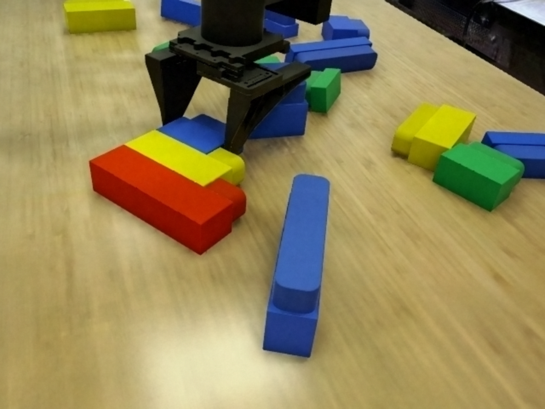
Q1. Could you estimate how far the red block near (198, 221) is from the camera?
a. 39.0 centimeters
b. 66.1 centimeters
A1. a.

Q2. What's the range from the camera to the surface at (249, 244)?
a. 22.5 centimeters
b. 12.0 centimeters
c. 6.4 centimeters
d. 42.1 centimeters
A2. d.

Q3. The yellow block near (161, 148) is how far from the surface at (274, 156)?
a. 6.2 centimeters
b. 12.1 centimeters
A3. b.

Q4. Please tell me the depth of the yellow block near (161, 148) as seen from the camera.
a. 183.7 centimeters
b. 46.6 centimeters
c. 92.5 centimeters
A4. b.

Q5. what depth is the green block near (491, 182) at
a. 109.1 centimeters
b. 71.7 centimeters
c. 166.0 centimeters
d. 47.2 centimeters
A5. d.

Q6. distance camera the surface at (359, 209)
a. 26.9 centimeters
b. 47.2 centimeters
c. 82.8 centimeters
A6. b.

